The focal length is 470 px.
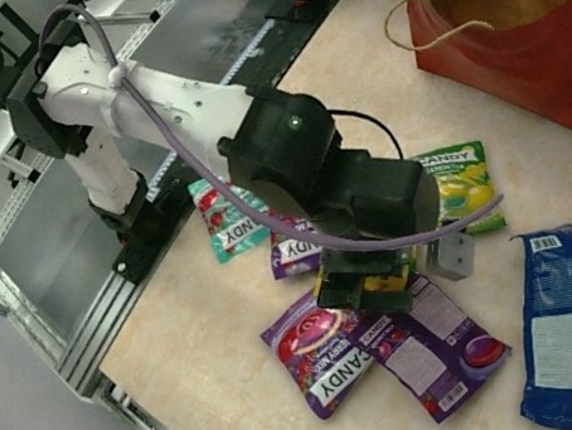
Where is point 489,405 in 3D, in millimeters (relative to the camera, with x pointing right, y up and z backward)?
(237, -213, -474)

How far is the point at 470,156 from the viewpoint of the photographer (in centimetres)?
62.5

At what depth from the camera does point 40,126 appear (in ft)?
1.24

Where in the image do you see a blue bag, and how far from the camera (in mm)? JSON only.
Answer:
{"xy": [566, 283], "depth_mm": 443}

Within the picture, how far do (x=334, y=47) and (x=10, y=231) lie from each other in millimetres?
830

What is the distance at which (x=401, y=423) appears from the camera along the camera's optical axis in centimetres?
50.3

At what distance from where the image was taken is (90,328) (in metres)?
0.75

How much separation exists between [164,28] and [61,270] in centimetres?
67.2

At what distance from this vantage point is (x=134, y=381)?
66.5 centimetres

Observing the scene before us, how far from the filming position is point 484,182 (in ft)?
1.94

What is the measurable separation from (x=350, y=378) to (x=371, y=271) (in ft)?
0.52

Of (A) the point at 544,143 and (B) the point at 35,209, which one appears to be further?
(B) the point at 35,209

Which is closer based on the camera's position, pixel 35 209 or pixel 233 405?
pixel 233 405

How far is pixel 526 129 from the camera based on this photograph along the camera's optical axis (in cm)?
62.6

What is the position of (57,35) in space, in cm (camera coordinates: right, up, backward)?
(-19.8, 16.2, -36.2)

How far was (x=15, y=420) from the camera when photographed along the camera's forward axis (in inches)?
18.27

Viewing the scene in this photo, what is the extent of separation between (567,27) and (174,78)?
40.4cm

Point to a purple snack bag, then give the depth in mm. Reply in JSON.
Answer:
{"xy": [434, 362], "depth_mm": 482}

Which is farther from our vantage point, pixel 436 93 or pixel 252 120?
pixel 436 93
